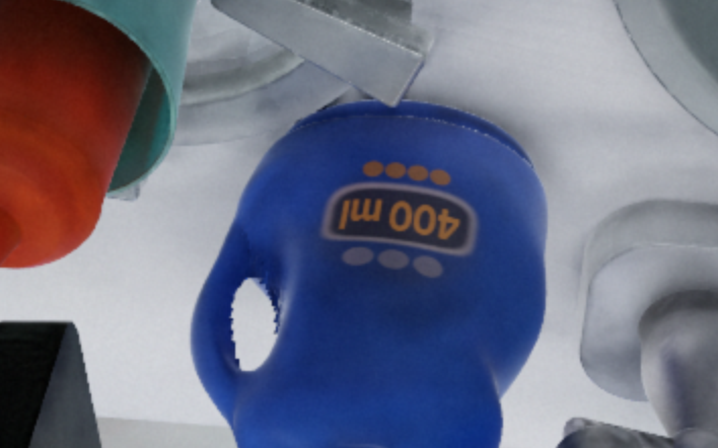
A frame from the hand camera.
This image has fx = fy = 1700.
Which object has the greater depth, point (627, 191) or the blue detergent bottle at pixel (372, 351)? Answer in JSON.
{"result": "point (627, 191)"}
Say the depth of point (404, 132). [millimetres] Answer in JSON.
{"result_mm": 392}
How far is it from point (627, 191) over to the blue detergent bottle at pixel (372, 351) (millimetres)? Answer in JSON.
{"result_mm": 104}
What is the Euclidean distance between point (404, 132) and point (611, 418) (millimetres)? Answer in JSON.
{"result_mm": 128}
